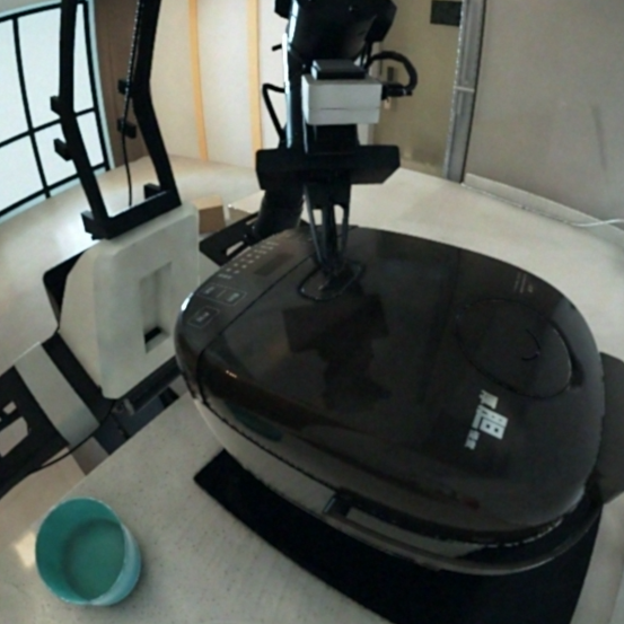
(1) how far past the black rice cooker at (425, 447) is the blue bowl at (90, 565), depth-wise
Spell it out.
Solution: four inches
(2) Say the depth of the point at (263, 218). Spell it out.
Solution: twenty-six inches
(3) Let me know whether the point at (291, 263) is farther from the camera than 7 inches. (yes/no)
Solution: yes
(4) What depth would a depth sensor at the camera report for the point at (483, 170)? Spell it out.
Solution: thirty-nine inches
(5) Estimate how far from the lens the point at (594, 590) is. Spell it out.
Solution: nine inches
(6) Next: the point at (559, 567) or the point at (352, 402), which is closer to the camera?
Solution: the point at (352, 402)
